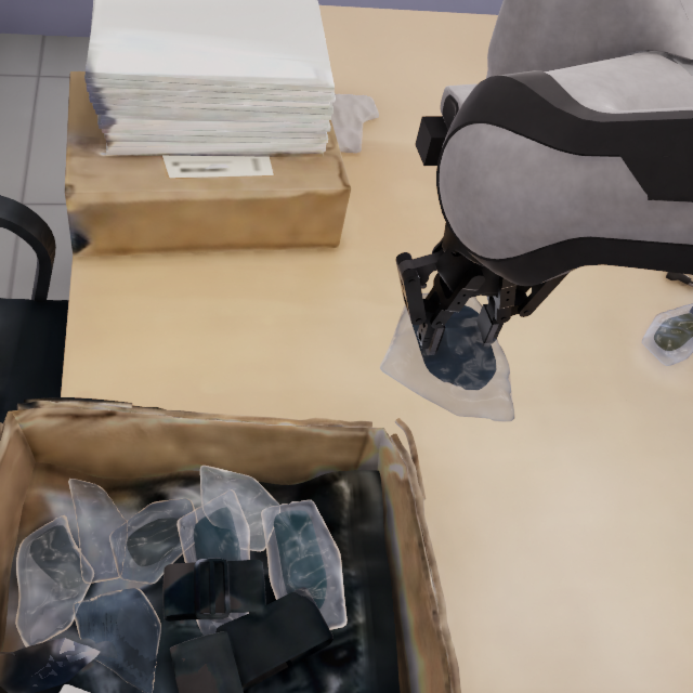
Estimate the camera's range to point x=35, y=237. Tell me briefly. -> Roughly 112.3cm.
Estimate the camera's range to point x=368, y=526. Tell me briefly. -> Roughly 71.0cm.
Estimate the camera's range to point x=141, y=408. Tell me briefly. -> Roughly 67.6cm.
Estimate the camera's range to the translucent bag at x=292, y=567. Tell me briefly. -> Roughly 63.9cm.
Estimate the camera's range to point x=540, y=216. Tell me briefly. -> Roughly 35.1cm.
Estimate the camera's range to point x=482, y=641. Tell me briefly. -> Roughly 76.5cm.
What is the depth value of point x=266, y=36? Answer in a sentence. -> Point x=266, y=36 sits about 100.6cm away.
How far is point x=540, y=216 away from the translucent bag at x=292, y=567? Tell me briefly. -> Estimated: 39.0cm.
